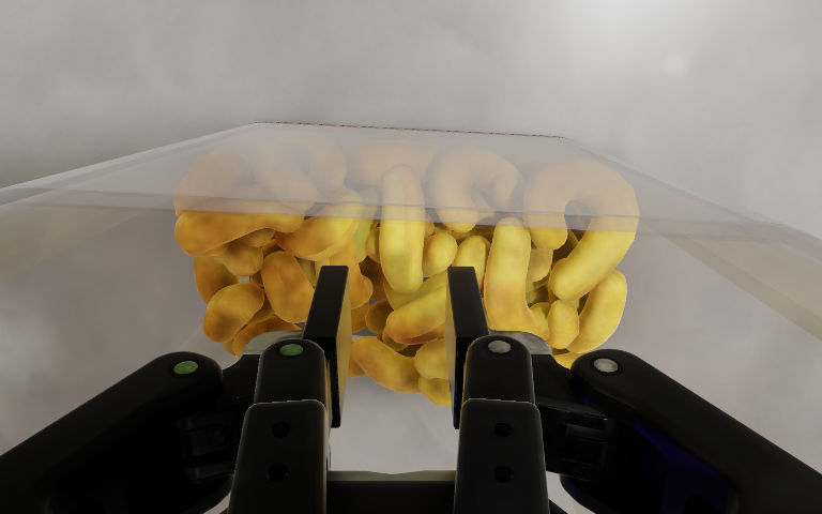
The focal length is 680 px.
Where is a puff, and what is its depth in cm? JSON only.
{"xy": [409, 273], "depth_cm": 22.2}
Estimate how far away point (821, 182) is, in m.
0.252
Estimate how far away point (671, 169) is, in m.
0.251
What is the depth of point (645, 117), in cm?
24.6
